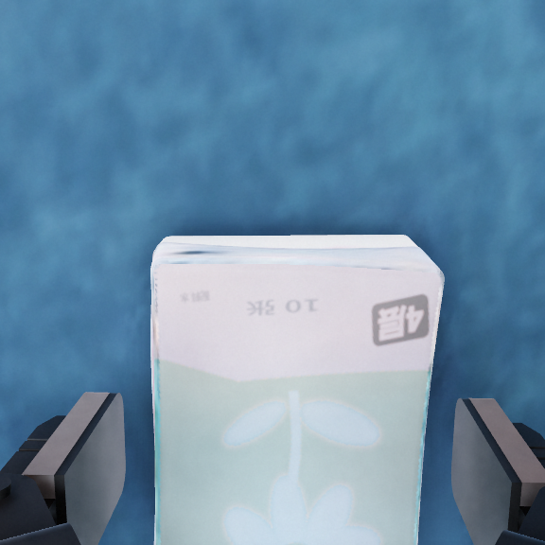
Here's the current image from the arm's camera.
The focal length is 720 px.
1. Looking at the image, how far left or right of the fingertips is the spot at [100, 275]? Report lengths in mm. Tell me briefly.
Close to 44 mm left.
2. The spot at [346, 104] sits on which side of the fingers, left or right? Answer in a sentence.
It's right for the spot at [346, 104].
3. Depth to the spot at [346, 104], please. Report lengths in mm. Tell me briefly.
161 mm or so.
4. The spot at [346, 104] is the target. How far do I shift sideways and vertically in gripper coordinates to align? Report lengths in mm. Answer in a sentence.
Move the gripper 13 mm right and 68 mm up.
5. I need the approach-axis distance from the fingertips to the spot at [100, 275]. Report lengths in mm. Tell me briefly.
About 26 mm.
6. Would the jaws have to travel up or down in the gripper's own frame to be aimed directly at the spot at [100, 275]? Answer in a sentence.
Move the gripper up.
